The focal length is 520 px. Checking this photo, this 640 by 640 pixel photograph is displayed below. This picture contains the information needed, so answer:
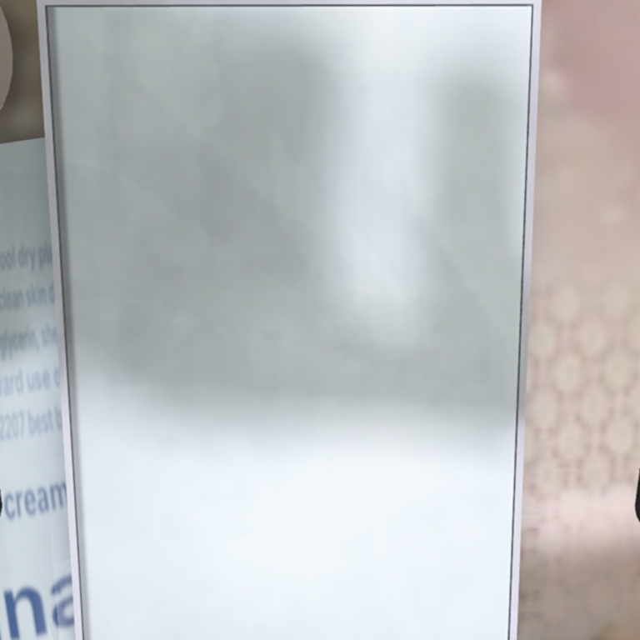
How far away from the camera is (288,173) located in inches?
3.88

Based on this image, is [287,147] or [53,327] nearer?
[287,147]

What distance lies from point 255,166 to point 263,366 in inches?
1.50

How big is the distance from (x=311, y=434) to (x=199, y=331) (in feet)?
0.098

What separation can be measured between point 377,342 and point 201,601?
0.065 metres

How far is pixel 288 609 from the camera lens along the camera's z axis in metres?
0.108

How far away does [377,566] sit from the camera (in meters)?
0.107

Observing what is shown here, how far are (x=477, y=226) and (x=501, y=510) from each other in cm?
5.7

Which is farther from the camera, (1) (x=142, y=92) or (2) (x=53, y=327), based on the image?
(2) (x=53, y=327)

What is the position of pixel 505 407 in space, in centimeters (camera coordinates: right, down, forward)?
(3.7, 1.7, 10.4)

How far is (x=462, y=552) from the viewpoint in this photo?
0.107 meters

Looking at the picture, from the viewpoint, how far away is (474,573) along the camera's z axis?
108 mm

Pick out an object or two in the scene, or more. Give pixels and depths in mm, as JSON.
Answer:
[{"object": "white box", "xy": [376, 379], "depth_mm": 103}]

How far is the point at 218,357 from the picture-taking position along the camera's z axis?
0.102 metres

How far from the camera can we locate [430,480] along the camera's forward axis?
0.105 meters

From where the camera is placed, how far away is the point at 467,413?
0.341ft

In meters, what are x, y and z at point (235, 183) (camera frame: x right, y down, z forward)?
(-0.016, -0.026, 0.099)
